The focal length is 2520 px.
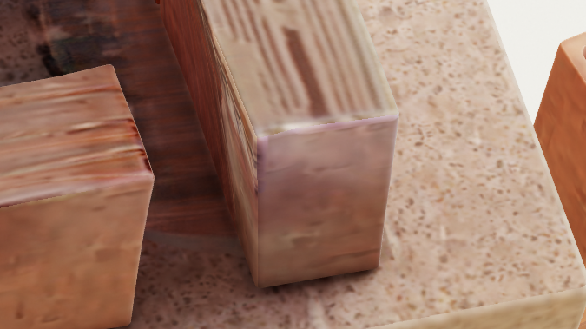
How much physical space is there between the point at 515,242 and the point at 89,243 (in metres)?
0.25

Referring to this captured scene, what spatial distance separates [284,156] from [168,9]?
187 millimetres

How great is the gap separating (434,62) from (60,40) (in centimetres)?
21.0

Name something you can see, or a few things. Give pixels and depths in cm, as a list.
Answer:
- brick (318, 100): 122.9 cm

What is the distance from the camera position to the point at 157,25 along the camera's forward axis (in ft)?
4.64

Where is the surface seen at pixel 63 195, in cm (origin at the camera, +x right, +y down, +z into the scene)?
(-10.8, 1.5, 119.1)

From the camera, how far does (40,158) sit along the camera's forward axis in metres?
1.20

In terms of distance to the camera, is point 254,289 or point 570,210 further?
point 570,210

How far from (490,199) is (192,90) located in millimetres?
173

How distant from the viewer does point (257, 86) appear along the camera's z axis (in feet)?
4.04

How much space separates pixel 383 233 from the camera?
1.35 metres

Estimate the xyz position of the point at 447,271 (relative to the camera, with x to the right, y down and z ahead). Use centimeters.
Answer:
(8.2, 5.7, 133.7)

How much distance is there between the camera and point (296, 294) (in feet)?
4.33

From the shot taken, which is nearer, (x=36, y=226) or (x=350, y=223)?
(x=36, y=226)

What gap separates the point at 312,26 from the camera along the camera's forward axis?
1256mm

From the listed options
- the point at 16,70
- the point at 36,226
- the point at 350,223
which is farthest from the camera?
the point at 16,70

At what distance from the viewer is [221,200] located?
1350mm

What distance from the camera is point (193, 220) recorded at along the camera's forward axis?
4.397ft
